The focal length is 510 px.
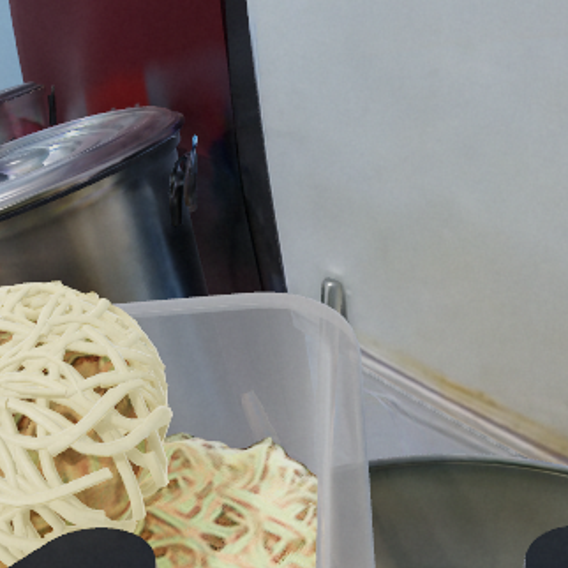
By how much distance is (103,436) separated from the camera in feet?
0.491

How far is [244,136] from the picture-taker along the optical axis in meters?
0.590

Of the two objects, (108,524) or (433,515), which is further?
(433,515)

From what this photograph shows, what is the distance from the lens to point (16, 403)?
0.481 ft

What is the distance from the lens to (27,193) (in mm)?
363

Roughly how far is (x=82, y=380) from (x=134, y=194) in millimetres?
316

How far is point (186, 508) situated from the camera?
18.9 cm

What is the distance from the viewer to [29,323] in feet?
0.565

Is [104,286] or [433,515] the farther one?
[104,286]

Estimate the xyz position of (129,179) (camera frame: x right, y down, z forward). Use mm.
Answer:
(-135, -91, 429)

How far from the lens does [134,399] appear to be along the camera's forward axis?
163mm

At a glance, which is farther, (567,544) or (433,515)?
(433,515)

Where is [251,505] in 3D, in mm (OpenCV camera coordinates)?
(-15, 88, 193)

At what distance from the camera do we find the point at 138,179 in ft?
1.466

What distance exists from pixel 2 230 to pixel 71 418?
282 millimetres

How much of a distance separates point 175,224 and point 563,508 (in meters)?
0.417
